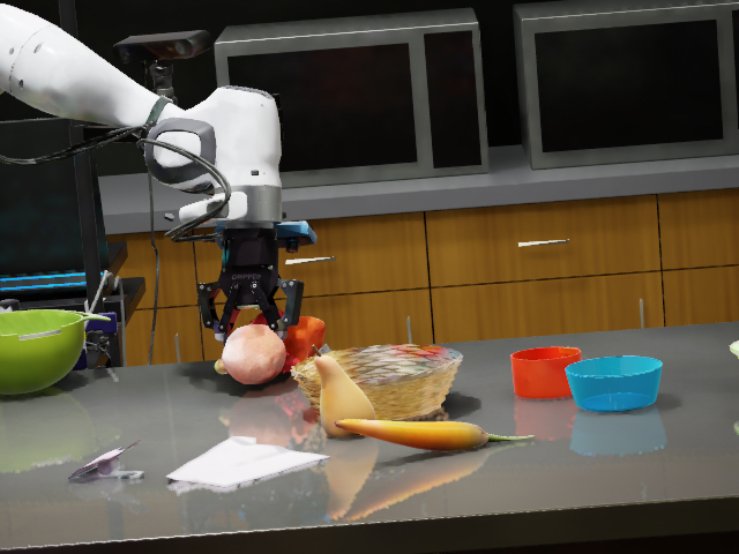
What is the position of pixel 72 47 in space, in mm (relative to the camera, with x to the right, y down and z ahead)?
(-393, -303, 3789)

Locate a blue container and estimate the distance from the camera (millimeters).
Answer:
[611,380], 3379 millimeters

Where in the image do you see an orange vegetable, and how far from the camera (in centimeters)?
(410,436), 323.1 centimeters

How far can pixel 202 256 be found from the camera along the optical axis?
5513 millimetres

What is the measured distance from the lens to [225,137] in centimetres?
367.0

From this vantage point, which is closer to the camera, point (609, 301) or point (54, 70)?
point (54, 70)

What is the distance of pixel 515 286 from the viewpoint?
551.8 centimetres

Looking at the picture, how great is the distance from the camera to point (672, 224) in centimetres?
549.5

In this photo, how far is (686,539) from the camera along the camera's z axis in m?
3.319

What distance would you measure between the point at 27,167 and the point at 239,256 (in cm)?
115.0

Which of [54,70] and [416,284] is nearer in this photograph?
[54,70]

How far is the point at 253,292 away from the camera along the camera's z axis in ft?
12.053

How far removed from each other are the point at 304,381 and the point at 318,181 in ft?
7.168

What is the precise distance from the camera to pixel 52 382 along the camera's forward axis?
3.793m

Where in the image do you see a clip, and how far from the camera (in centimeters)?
(109,463), 326.3 centimeters

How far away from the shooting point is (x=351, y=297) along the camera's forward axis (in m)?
5.524

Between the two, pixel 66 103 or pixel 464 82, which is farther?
pixel 464 82

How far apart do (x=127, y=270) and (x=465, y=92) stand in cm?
74.4

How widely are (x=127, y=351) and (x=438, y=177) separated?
698 millimetres

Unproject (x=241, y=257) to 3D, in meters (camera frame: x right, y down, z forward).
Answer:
(-0.163, -0.024, 3.666)

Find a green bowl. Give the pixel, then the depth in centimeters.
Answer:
[50,357], 374.8 centimeters

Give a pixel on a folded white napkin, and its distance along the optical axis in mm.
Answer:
(237, 456), 3299 mm
